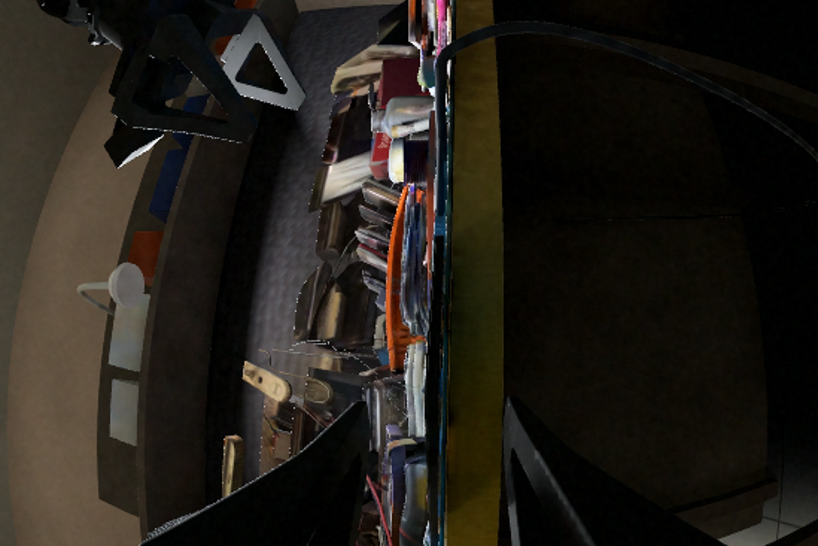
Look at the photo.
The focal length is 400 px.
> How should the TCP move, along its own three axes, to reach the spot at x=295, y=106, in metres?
0.11 meters left, 0.09 meters up, 0.21 meters forward
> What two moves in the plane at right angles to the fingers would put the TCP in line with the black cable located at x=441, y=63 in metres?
0.00 meters right, 0.10 meters up
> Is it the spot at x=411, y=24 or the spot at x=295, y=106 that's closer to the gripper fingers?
the spot at x=295, y=106
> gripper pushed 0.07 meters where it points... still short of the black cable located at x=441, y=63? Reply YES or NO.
YES
